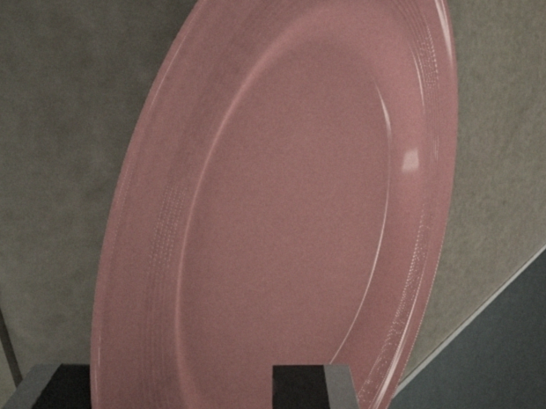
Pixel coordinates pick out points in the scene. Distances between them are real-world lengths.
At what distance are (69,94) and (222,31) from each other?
4.7cm

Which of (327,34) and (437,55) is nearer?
(327,34)

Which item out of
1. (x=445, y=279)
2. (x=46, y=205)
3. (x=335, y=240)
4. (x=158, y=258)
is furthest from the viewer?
(x=445, y=279)

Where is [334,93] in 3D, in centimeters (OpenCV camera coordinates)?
(2.1, -3.8, 15.8)

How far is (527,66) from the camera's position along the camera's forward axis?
12.08 inches

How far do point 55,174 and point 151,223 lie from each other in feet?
0.154

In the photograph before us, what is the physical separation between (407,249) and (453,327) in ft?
0.481

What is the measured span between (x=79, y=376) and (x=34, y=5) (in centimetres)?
7.9

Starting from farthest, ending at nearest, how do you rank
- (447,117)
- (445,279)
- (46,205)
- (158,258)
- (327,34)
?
(445,279), (447,117), (327,34), (46,205), (158,258)

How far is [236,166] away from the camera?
0.404 feet

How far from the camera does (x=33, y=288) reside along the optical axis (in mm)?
120

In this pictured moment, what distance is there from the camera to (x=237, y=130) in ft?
0.392

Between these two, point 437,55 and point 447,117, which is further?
point 447,117

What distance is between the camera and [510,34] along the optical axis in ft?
0.906

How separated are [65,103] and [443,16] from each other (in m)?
0.140

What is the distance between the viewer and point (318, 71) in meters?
0.146

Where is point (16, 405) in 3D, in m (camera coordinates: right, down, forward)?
(-0.042, 0.033, 0.077)

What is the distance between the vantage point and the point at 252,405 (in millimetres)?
151

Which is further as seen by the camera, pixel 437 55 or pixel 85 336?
pixel 437 55

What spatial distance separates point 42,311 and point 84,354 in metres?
0.019

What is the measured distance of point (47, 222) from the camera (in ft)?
0.384

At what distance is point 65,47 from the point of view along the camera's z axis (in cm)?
10.9

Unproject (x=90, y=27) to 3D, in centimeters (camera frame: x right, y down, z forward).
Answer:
(-4.4, -4.2, 11.2)
